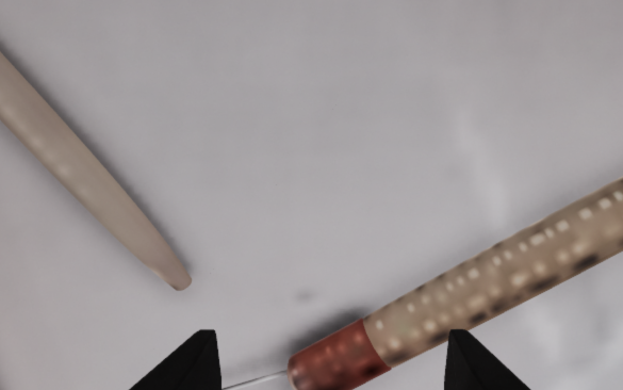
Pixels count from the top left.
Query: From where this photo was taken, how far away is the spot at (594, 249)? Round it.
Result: The range from the camera to the spot at (594, 249) is 22 cm.
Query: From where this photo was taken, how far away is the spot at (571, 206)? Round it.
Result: The range from the camera to the spot at (571, 206) is 23 cm.
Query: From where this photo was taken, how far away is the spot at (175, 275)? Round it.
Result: The range from the camera to the spot at (175, 275) is 23 cm.
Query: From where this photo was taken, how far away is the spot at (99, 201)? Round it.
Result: The range from the camera to the spot at (99, 201) is 22 cm.
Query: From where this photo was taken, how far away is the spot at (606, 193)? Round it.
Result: The range from the camera to the spot at (606, 193) is 22 cm.
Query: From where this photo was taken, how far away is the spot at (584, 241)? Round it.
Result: The range from the camera to the spot at (584, 241) is 22 cm.
